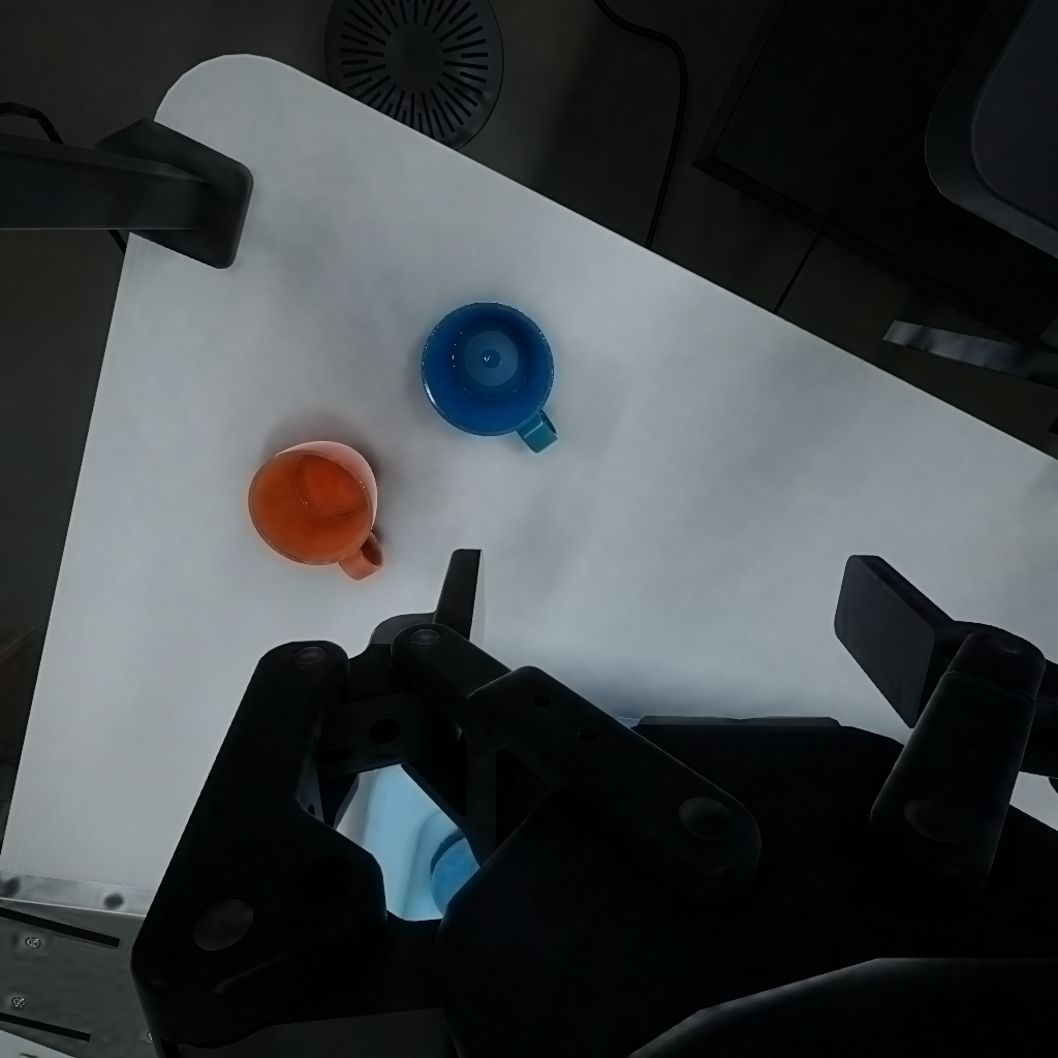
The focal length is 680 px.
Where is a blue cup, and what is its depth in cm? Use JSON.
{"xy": [474, 381], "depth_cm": 33.8}
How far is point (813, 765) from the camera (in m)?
0.091
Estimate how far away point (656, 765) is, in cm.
8.1
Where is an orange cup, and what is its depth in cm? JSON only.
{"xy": [294, 502], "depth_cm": 35.6}
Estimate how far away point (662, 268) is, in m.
0.321
